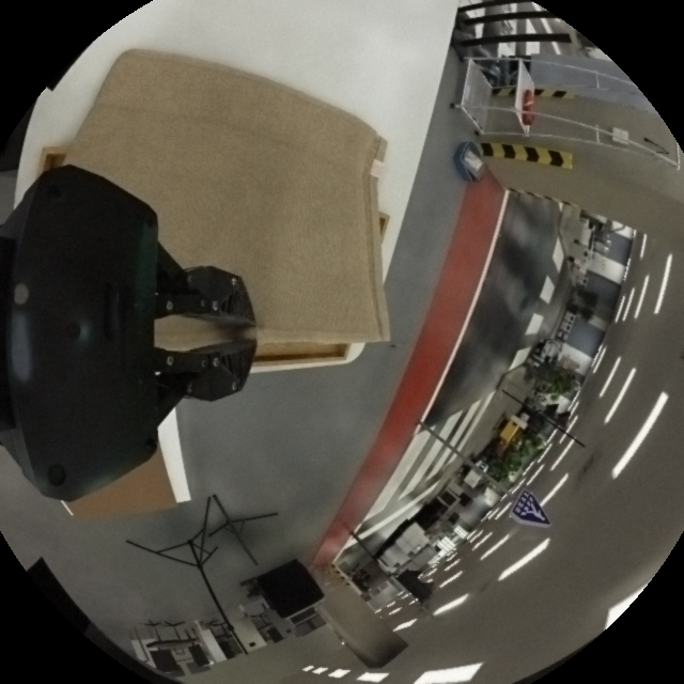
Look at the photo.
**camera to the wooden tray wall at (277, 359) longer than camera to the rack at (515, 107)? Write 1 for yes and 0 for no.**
0

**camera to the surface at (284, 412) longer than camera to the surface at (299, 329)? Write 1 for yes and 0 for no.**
1

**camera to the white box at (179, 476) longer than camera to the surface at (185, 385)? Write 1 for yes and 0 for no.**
1

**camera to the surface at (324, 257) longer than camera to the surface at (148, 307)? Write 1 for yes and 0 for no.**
1

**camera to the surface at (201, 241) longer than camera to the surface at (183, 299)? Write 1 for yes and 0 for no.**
1

